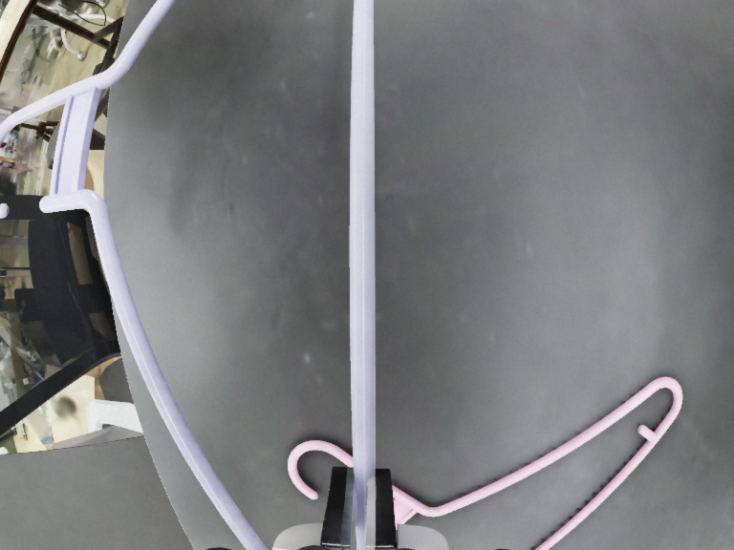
(1) Of the point at [37, 459] and the purple hanger at [71, 190], is the latter farther from the camera? Return a boolean.
Solution: False
(2) Of the point at [239, 142] and the point at [497, 41], is the latter farther from the camera? Return a boolean.
Solution: False
(3) Of the pink hanger at [403, 502] and the point at [269, 442], is the latter farther from the camera? Return a boolean.
Solution: True
(4) Of the point at [271, 183] and the point at [499, 407], is the latter farther from the camera? Return a boolean.
Solution: False
